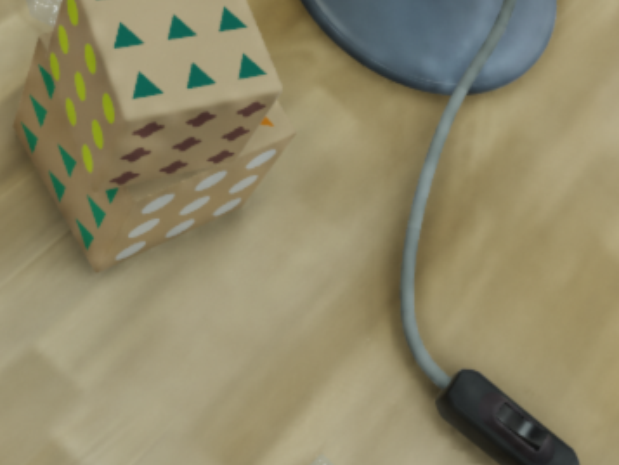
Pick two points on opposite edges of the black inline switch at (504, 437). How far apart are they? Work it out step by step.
Real span: about 2.3 cm
Endpoints: (490, 456), (527, 411)
Apparent span = sqrt((527 - 490)^2 + (456 - 411)^2) = 58 px
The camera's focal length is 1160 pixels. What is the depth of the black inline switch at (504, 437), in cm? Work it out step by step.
Distance = focal length * real span / apparent span = 1160 * 2.3 / 58 = 46.0 cm
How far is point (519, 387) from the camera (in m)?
0.50
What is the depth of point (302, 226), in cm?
49.3
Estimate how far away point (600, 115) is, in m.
0.59
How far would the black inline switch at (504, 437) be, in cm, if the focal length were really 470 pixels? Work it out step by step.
Distance = focal length * real span / apparent span = 470 * 2.3 / 58 = 18.6 cm
